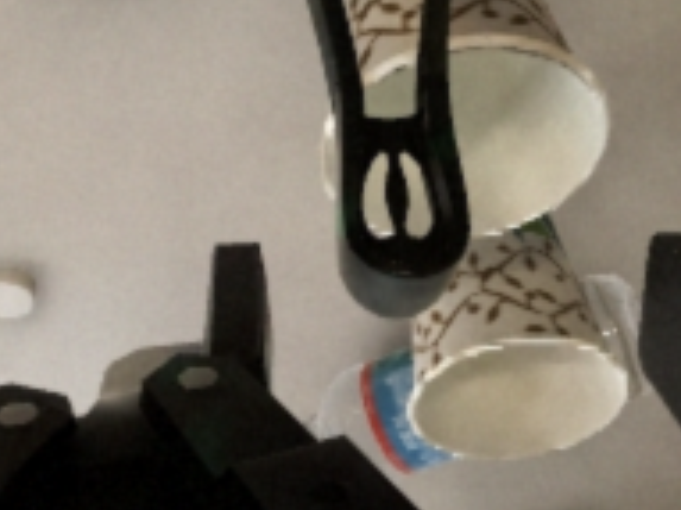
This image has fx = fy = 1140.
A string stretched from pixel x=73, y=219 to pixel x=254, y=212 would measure 8.5cm.
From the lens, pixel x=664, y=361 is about 16.5cm away.
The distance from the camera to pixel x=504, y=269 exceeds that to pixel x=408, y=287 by 25.4cm.
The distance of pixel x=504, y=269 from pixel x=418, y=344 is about 4.6cm.
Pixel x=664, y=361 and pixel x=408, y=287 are 5.9cm apart.
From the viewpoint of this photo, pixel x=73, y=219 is 52.7cm away.
